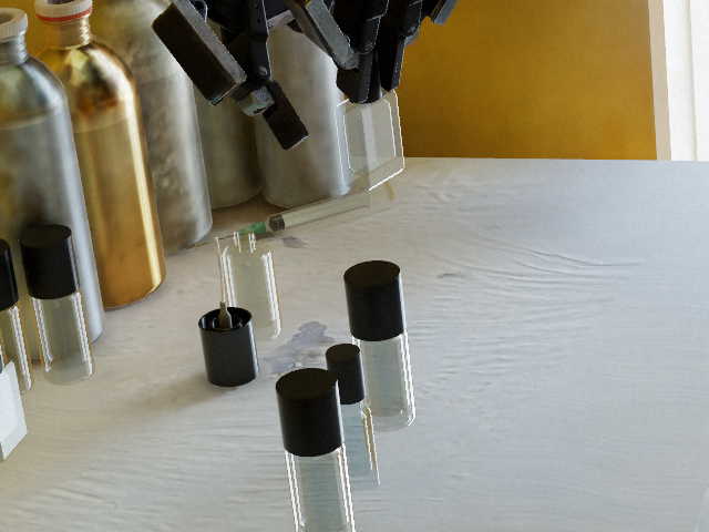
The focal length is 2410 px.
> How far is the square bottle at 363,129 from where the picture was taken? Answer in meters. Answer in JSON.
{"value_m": 1.4}
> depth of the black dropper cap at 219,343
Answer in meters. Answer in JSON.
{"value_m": 1.4}
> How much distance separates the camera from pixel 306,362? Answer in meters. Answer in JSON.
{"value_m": 1.4}
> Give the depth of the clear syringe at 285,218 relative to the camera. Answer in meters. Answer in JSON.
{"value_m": 1.6}
